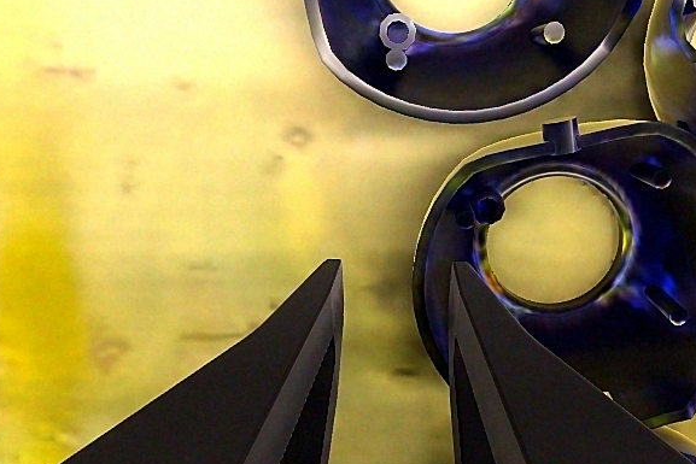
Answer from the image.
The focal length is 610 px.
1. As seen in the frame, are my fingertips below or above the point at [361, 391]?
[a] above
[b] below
a
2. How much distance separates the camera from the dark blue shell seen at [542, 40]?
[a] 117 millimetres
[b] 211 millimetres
a
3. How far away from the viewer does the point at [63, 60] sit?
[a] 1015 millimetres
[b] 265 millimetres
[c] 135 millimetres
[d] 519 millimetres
c
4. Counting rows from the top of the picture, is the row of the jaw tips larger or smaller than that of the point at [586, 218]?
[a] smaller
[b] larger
b
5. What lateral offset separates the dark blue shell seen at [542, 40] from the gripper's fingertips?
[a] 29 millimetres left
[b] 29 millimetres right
b
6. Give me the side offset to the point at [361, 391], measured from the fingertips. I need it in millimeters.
11 millimetres left
